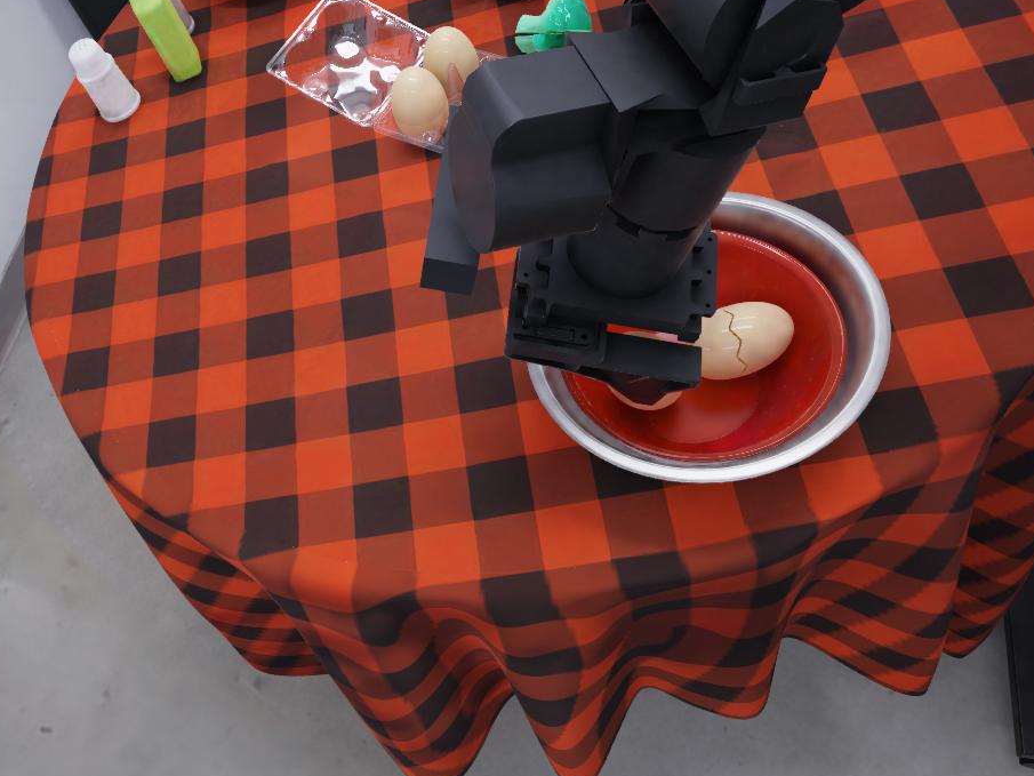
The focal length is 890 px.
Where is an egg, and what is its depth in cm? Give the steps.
Location: (410, 97)
Opposite edges: (391, 107), (444, 91)
Size in the image = sqrt((444 - 391)**2 + (107 - 91)**2) = 55 px
True size ~ 4.3 cm
Depth = focal length * true size / size in the image = 890 * 4.3 / 55 = 69.6 cm
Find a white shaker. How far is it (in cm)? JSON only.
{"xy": [90, 74], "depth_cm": 82.2}
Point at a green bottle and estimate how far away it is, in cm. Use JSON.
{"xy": [168, 45], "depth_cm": 82.9}
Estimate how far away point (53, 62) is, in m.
1.86
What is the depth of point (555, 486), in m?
0.58
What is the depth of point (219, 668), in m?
1.39
